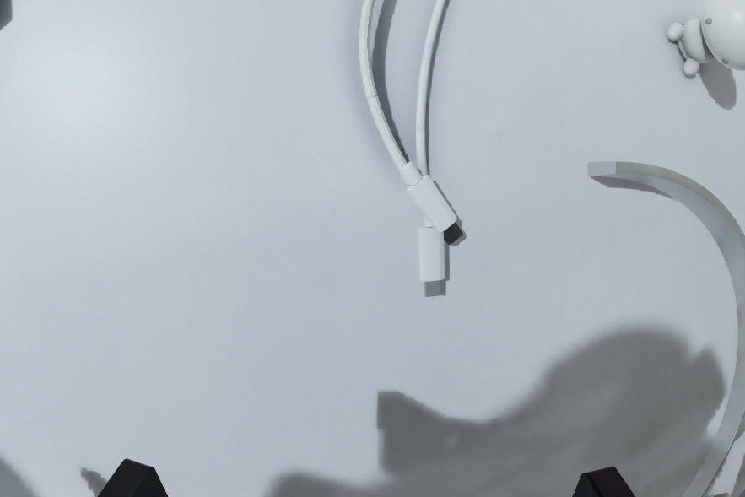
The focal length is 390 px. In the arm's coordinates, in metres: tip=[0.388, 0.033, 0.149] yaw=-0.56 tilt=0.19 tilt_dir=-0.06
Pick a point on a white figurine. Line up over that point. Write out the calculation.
White figurine: pixel (722, 35)
Going straight down, the gripper lands at: (339, 344)
Offset right in the picture ≈ 0.204 m
Offset up in the picture ≈ 0.155 m
Picture right, in the arm's axes = (cos(yaw), sin(yaw)) = (cos(-0.56), sin(-0.56)) = (0.847, -0.531)
Picture up, in the arm's axes = (-sin(yaw), cos(yaw)) = (0.531, 0.847)
Move = offset right × picture right + offset up × picture up = 0.204 × (0.847, -0.531) + 0.155 × (0.531, 0.847) = (0.255, 0.023) m
Target = tip + move = (0.388, 0.033) + (0.255, 0.023) = (0.643, 0.056) m
Distance to move = √(0.255² + 0.023²) = 0.256 m
Already lined up (within 0.02 m)? 0.256 ≥ 0.02, so no
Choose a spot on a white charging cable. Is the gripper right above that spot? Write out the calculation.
White charging cable: pixel (433, 30)
Going straight down, the gripper lands at: (339, 344)
Offset right in the picture ≈ 0.039 m
Offset up in the picture ≈ 0.133 m
Picture right, in the arm's axes = (cos(yaw), sin(yaw)) = (cos(-0.56), sin(-0.56)) = (0.847, -0.531)
Picture up, in the arm's axes = (-sin(yaw), cos(yaw)) = (0.531, 0.847)
Move = offset right × picture right + offset up × picture up = 0.039 × (0.847, -0.531) + 0.133 × (0.531, 0.847) = (0.104, 0.092) m
Target = tip + move = (0.388, 0.033) + (0.104, 0.092) = (0.492, 0.125) m
Distance to move = √(0.104² + 0.092²) = 0.139 m
Lined up (within 0.02 m)? 0.139 ≥ 0.02, so no
